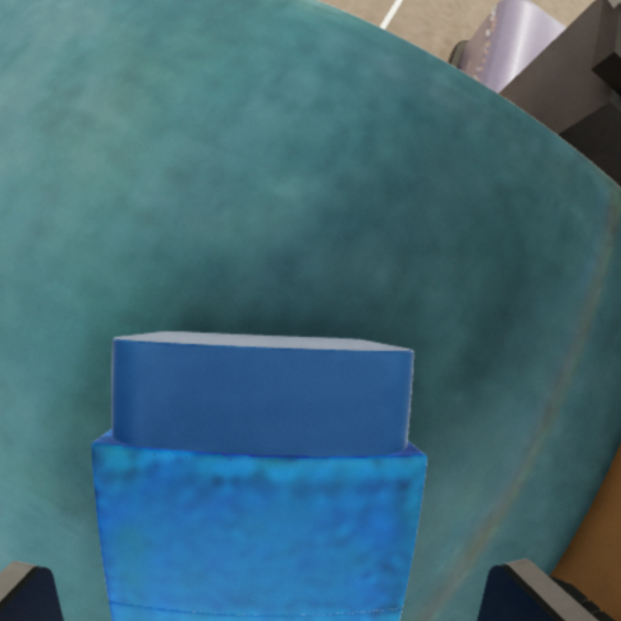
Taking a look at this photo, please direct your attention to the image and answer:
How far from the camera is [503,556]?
5.73 inches

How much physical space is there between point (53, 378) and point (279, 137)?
113 millimetres

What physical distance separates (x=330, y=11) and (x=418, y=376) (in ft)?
0.464

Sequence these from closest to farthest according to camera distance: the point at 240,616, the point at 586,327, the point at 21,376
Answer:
1. the point at 240,616
2. the point at 21,376
3. the point at 586,327

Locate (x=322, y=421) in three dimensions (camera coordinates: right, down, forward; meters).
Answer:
(0.002, 0.020, 0.077)

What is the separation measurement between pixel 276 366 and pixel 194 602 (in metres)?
0.052

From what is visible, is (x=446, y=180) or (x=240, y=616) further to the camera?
(x=446, y=180)

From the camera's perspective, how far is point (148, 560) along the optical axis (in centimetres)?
7.1

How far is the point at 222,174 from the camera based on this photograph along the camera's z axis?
0.136m

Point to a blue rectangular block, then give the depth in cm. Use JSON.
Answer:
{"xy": [245, 579], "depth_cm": 7.3}

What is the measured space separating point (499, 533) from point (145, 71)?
222mm

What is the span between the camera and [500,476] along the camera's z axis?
0.146 metres

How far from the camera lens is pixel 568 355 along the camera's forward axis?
0.492 feet

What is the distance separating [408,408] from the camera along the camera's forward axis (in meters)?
0.082

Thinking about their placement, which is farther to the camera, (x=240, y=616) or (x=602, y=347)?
(x=602, y=347)

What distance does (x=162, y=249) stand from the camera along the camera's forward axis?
0.437 ft

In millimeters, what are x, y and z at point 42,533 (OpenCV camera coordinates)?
(-98, 85, 125)

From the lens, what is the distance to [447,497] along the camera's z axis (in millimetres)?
143
